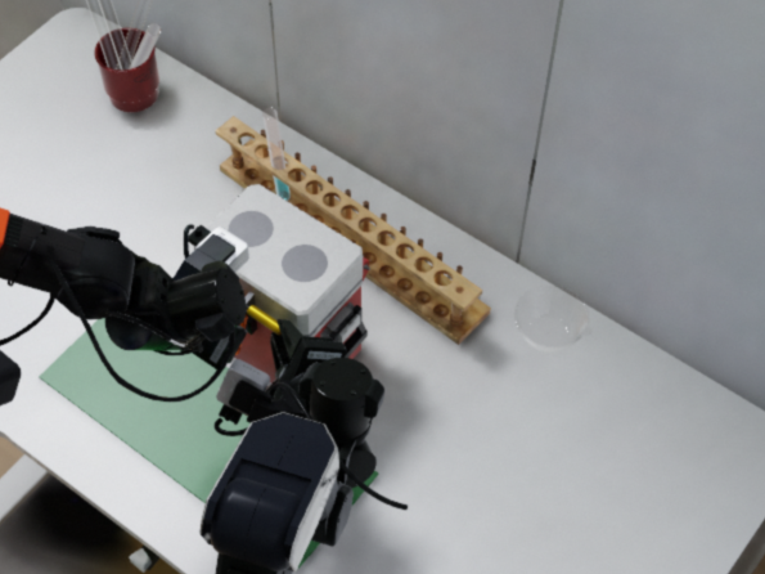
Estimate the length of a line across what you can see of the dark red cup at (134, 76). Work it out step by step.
True size ≈ 7.9 cm
Edge pixels: (101, 76), (159, 76)
Size in pixels = 159 − 101 = 58 px
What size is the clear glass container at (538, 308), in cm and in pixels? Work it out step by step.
True size ≈ 8.3 cm
Edge pixels: (521, 334), (582, 299)
Size in pixels = √((582 − 521)² + (334 − 299)²) = 70 px
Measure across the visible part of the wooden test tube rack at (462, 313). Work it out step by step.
True size ≈ 41.4 cm
Edge pixels: (217, 128), (481, 321)
Size in pixels = √((481 − 217)² + (321 − 128)²) = 327 px
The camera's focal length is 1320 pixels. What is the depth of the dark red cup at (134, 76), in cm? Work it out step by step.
Depth = focal length × true size / size in pixels = 1320 × 7.9 / 58 = 179.8 cm
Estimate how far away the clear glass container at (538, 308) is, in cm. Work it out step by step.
Depth = focal length × true size / size in pixels = 1320 × 8.3 / 70 = 156.5 cm
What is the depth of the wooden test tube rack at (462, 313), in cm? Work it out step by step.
Depth = focal length × true size / size in pixels = 1320 × 41.4 / 327 = 167.1 cm
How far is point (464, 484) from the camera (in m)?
1.494
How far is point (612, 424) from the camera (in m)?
1.528
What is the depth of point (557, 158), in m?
1.469
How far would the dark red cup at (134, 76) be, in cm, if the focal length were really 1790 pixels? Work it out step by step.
Depth = focal length × true size / size in pixels = 1790 × 7.9 / 58 = 243.8 cm
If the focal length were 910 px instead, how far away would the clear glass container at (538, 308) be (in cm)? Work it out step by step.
Depth = focal length × true size / size in pixels = 910 × 8.3 / 70 = 107.9 cm
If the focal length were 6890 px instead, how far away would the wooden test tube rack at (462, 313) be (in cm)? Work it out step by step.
Depth = focal length × true size / size in pixels = 6890 × 41.4 / 327 = 872.3 cm
